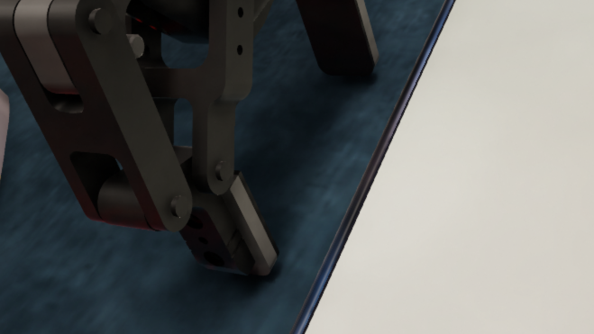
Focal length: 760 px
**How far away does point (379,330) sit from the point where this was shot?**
193 millimeters

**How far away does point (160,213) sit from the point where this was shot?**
170 millimeters

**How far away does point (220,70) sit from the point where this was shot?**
180 millimeters

